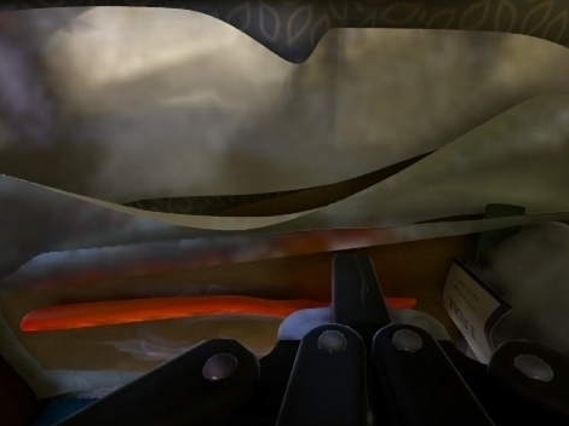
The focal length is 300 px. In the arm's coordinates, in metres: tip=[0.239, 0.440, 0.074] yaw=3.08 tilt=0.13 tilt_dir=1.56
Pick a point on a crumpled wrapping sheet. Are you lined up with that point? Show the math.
Crumpled wrapping sheet: at (39, 173)
Going straight down, the gripper lands at: (345, 248)
Offset right in the image ≈ -0.107 m
Offset up in the image ≈ 0.031 m
Image right, in the arm's axes = (cos(yaw), sin(yaw)) = (cos(3.08), sin(3.08)) = (-0.998, 0.062)
Image up, in the arm's axes = (-sin(yaw), cos(yaw)) = (-0.062, -0.998)
Move = offset right × image right + offset up × image up = -0.107 × (-0.998, 0.062) + 0.031 × (-0.062, -0.998) = (0.105, -0.038) m
Goal = tip + move = (0.239, 0.440) + (0.105, -0.038) = (0.344, 0.402) m
Distance to move = √(0.105² + (-0.038)²) = 0.112 m
Lined up (within 0.02 m)? 0.112 ≥ 0.02, so no
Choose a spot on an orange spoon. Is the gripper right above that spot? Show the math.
Orange spoon: at (178, 304)
Going straight down, the gripper lands at: (345, 248)
Offset right in the image ≈ -0.065 m
Offset up in the image ≈ -0.018 m
Image right, in the arm's axes = (cos(yaw), sin(yaw)) = (cos(3.08), sin(3.08)) = (-0.998, 0.062)
Image up, in the arm's axes = (-sin(yaw), cos(yaw)) = (-0.062, -0.998)
Move = offset right × image right + offset up × image up = -0.065 × (-0.998, 0.062) + (-0.018) × (-0.062, -0.998) = (0.066, 0.014) m
Goal = tip + move = (0.239, 0.440) + (0.066, 0.014) = (0.305, 0.454) m
Distance to move = √(0.066² + 0.014²) = 0.067 m
Lined up (within 0.02 m)? 0.067 ≥ 0.02, so no
